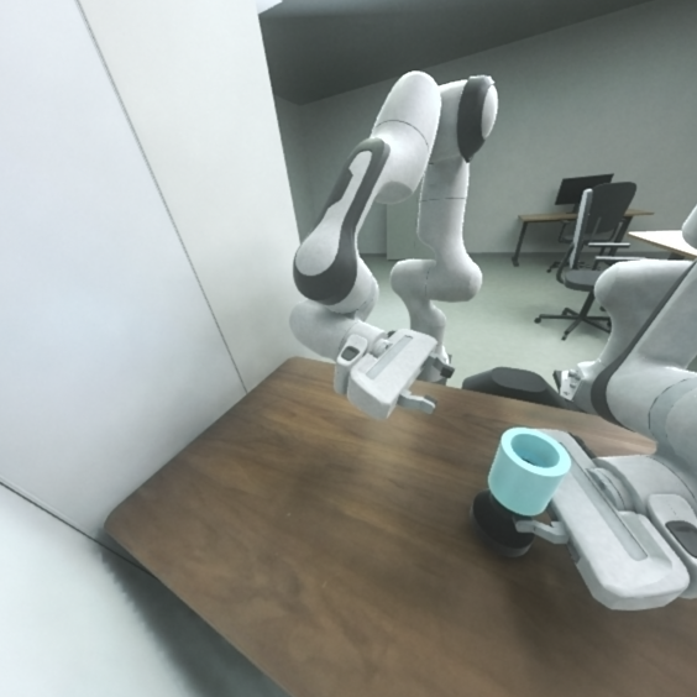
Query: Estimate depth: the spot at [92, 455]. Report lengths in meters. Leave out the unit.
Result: 0.413
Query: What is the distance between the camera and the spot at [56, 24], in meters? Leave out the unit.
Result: 0.341
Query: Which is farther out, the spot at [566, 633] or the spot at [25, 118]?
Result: spot at [25, 118]
